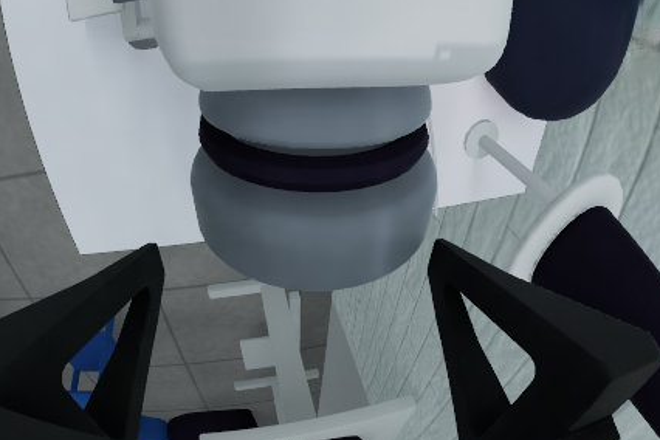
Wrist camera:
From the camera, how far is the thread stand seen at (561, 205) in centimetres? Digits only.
12.9
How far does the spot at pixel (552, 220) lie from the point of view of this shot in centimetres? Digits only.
13.2
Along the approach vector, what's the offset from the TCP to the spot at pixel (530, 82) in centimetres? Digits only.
16.6
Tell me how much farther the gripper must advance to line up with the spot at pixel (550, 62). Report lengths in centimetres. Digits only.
14.9
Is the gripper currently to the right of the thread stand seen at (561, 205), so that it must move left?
No
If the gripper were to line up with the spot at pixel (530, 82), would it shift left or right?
right
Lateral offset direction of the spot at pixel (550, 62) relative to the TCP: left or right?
right
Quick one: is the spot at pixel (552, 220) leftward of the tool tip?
No
